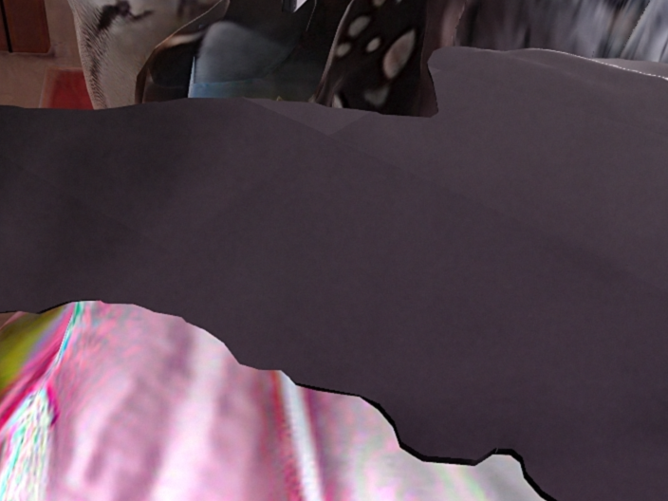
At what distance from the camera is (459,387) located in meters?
0.258

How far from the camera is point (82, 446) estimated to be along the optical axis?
297 millimetres

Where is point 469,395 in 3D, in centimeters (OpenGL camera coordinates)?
(3.8, -4.1, -25.7)

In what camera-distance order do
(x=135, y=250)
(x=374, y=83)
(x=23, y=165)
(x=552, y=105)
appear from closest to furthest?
(x=135, y=250)
(x=23, y=165)
(x=552, y=105)
(x=374, y=83)

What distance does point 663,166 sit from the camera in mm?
345

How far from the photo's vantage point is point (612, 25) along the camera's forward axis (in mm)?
590

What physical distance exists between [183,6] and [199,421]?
748 millimetres

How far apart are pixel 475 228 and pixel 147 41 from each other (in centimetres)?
73.7

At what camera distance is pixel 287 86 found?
0.886 meters

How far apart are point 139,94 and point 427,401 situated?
2.374 feet

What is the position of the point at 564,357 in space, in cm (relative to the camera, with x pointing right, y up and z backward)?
(6.7, -3.1, -26.9)

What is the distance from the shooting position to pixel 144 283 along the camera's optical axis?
27.7 centimetres

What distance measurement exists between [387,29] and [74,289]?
505 millimetres

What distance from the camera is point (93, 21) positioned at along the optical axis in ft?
3.203

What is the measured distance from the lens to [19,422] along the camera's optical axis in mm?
295

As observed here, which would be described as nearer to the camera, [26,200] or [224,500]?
[224,500]

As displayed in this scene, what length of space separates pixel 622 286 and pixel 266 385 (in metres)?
0.117

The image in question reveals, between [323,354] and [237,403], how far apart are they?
0.141 feet

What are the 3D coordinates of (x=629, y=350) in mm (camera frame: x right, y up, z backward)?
(87, -30, -274)

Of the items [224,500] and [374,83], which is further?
[374,83]

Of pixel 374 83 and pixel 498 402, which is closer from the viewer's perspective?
pixel 498 402

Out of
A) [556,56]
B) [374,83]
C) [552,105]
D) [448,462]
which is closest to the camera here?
[448,462]

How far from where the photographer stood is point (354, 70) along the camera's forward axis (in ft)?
2.397
